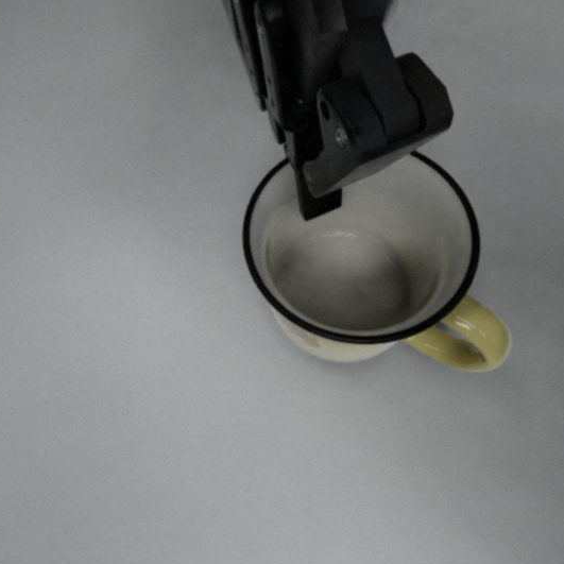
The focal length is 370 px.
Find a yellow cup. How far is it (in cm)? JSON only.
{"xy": [377, 301], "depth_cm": 22.0}
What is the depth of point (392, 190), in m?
0.186
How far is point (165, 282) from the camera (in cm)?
25.7
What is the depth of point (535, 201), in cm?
24.5
